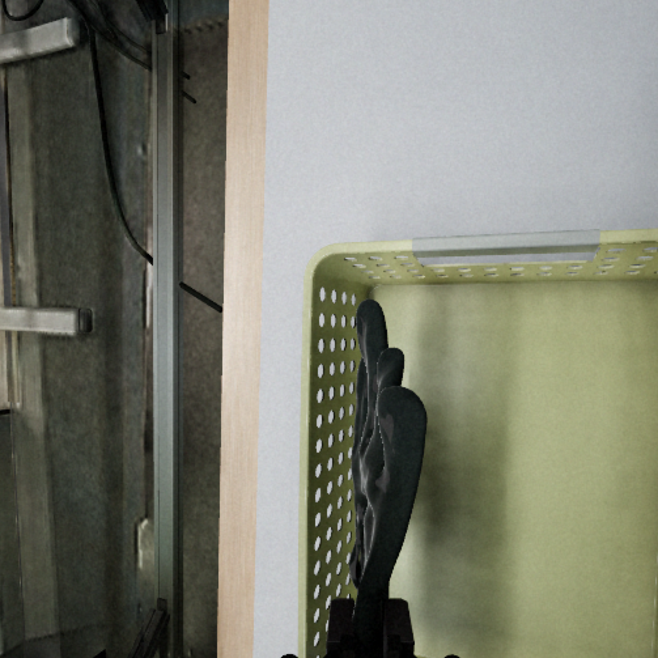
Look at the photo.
1. Gripper needs to go left or right to reach the green plastic basket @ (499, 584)?
A: left
B: right
B: right
2. How far in front of the end effector tip, along its axis, is the green plastic basket?
A: 37 centimetres
B: 21 centimetres
C: 12 centimetres
D: 7 centimetres
C: 12 centimetres
